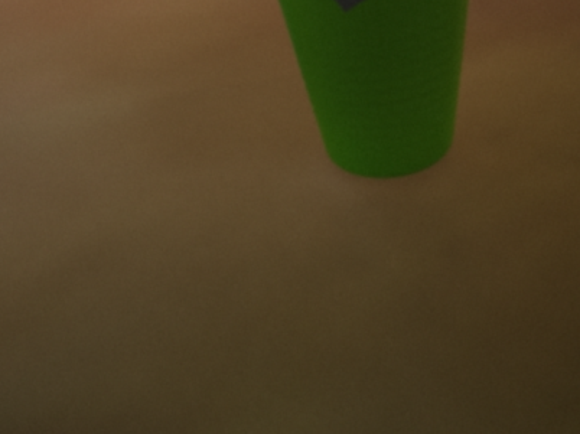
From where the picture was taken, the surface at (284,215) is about 340 millimeters away.
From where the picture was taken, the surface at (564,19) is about 441 millimeters away.
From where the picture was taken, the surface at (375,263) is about 308 millimeters away.
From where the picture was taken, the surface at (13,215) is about 368 millimeters away.
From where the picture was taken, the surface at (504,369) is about 260 millimeters away.
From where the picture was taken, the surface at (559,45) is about 420 millimeters away.
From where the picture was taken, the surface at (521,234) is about 309 millimeters away.
